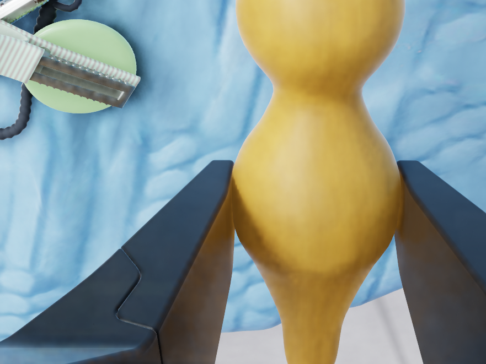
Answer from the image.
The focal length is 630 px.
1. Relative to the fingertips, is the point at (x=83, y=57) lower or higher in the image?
Higher.
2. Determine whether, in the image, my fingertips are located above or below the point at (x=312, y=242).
Above.
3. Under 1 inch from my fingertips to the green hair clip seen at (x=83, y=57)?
No.
